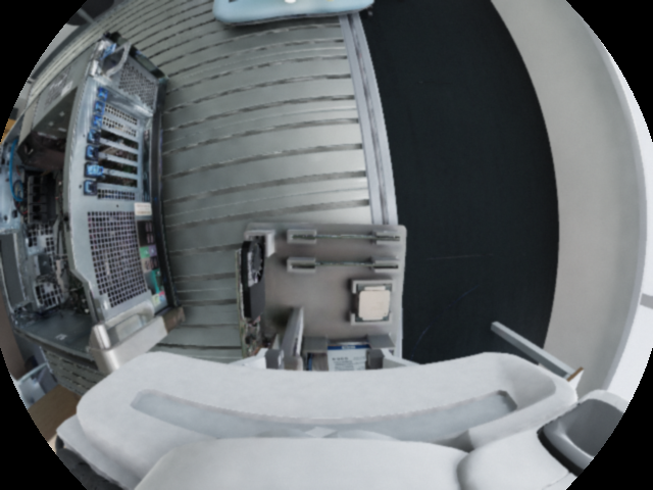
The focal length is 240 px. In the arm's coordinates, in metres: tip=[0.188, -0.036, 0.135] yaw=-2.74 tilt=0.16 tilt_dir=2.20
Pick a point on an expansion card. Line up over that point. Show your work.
Expansion card: at (252, 258)
Going straight down, the gripper lands at: (320, 288)
Error right in the image ≈ -0.075 m
Error up in the image ≈ 0.053 m
Image right, in the arm's axes = (cos(yaw), sin(yaw)) = (cos(-2.74), sin(-2.74)) = (-0.920, -0.391)
Image up, in the arm's axes = (-sin(yaw), cos(yaw)) = (0.391, -0.920)
Move = error right · image right + error up · image up = -0.075 · (-0.920, -0.391) + 0.053 · (0.391, -0.920) = (0.090, -0.019) m
New position = tip + move = (0.188, -0.036) + (0.090, -0.019) = (0.278, -0.055) m
Length of the move = √(0.090² + (-0.019)²) = 0.092 m
Already lined up (within 0.02 m)? 0.092 ≥ 0.02, so no
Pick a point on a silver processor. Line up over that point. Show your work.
Silver processor: at (371, 301)
Going straight down, the gripper lands at: (320, 288)
Error right in the image ≈ 0.069 m
Error up in the image ≈ -0.015 m
Image right, in the arm's axes = (cos(yaw), sin(yaw)) = (cos(-2.74), sin(-2.74)) = (-0.920, -0.391)
Image up, in the arm's axes = (-sin(yaw), cos(yaw)) = (0.391, -0.920)
Move = error right · image right + error up · image up = 0.069 · (-0.920, -0.391) + (-0.015) · (0.391, -0.920) = (-0.069, -0.013) m
New position = tip + move = (0.188, -0.036) + (-0.069, -0.013) = (0.119, -0.049) m
Length of the move = √((-0.069)² + (-0.013)²) = 0.070 m
Already lined up (within 0.02 m)? 0.070 ≥ 0.02, so no
